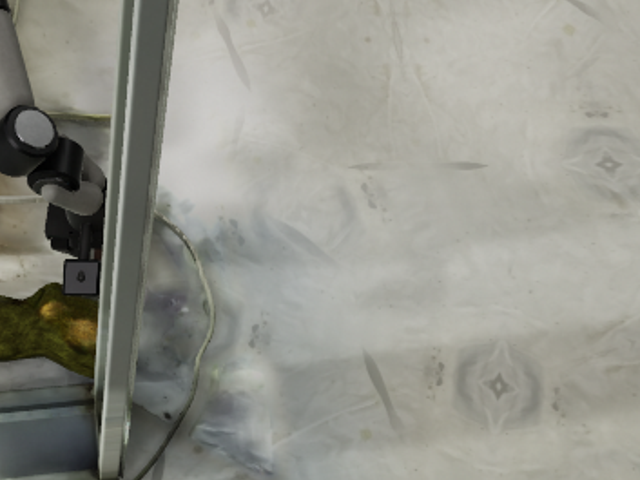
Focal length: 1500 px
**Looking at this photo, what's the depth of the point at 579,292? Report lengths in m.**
2.03 metres

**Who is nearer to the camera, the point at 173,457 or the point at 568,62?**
the point at 173,457

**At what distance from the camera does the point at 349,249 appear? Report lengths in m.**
2.00 metres

